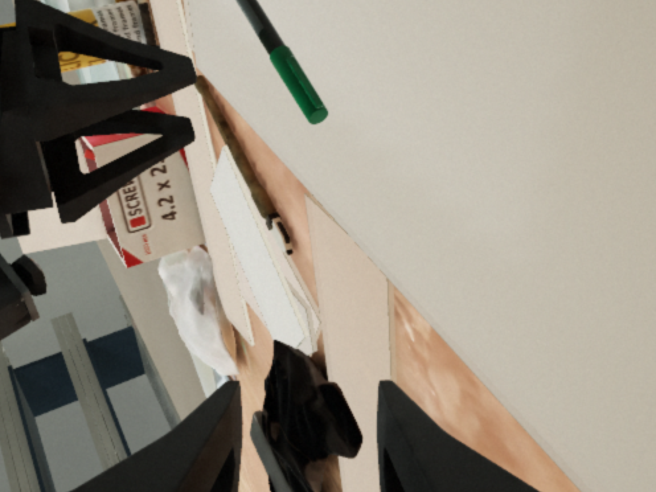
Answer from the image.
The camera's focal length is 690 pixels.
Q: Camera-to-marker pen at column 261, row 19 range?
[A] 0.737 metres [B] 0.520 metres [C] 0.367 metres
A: C
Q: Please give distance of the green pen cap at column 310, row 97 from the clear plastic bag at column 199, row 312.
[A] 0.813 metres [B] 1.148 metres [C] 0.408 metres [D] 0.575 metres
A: C
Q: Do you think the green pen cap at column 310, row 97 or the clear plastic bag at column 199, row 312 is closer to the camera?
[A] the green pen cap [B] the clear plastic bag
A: A
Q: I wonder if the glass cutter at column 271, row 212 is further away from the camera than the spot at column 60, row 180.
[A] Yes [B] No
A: A
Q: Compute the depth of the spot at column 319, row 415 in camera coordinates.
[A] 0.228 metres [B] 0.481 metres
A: B
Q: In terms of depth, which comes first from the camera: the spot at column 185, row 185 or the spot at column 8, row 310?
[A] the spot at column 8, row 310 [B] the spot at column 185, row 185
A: A
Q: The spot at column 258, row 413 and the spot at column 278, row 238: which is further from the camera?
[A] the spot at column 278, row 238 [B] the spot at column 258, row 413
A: B
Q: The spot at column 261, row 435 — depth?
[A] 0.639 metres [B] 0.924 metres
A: A
